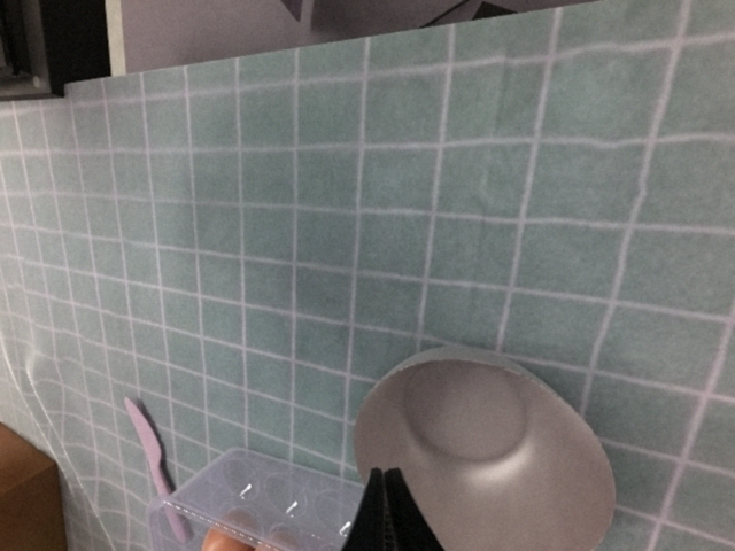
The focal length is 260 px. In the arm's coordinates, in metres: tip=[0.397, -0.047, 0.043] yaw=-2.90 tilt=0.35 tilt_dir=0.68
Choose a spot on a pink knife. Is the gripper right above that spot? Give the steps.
Pink knife: at (145, 436)
Spot straight below the gripper: (414, 381)
Error right in the picture ≈ -0.284 m
Error up in the picture ≈ -0.119 m
Picture right, in the arm's axes = (cos(yaw), sin(yaw)) = (cos(-2.90), sin(-2.90)) = (-0.971, -0.239)
Picture up, in the arm's axes = (-sin(yaw), cos(yaw)) = (0.239, -0.971)
Move = error right × picture right + error up × picture up = -0.284 × (-0.971, -0.239) + (-0.119) × (0.239, -0.971) = (0.247, 0.183) m
New position = tip + move = (0.397, -0.047) + (0.247, 0.183) = (0.644, 0.136) m
Distance to move = √(0.247² + 0.183²) = 0.307 m
Lined up (within 0.02 m)? 0.307 ≥ 0.02, so no
